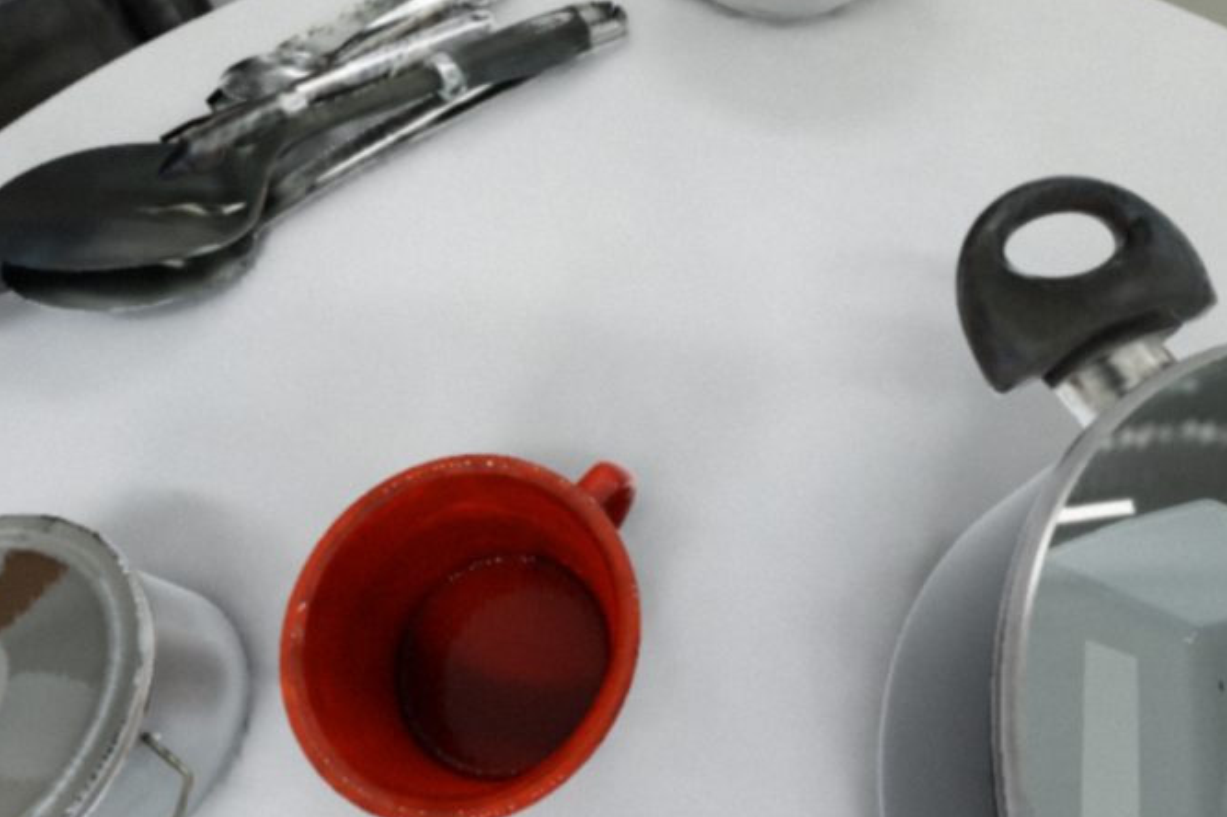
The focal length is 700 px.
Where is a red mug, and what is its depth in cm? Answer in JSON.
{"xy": [453, 724], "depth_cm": 23.9}
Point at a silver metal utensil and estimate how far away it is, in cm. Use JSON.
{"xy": [273, 72], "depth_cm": 38.3}
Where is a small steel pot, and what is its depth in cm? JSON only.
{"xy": [148, 762], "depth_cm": 19.2}
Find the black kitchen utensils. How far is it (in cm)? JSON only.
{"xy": [94, 234], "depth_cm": 31.4}
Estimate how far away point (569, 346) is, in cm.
31.6
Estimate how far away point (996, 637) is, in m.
0.153
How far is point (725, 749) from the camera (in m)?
0.238
